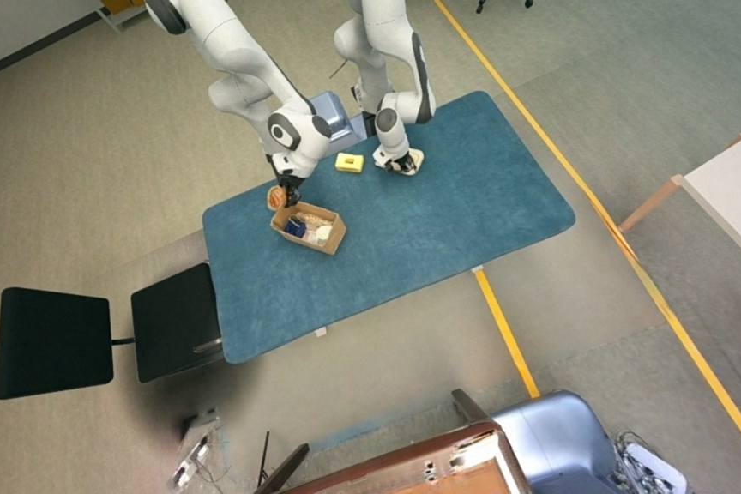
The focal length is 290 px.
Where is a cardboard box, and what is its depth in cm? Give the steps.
Position in the image: (280, 217)
Opposite edges: (275, 213), (342, 237)
Span in the image = sqrt((342 - 275)^2 + (237 - 213)^2) = 71 px
True span: about 27.9 cm
Distance from the camera = focal length * true span / span in the image = 290 * 27.9 / 71 = 114.0 cm
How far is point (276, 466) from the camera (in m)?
1.655
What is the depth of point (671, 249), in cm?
160.6
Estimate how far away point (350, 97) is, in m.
2.358
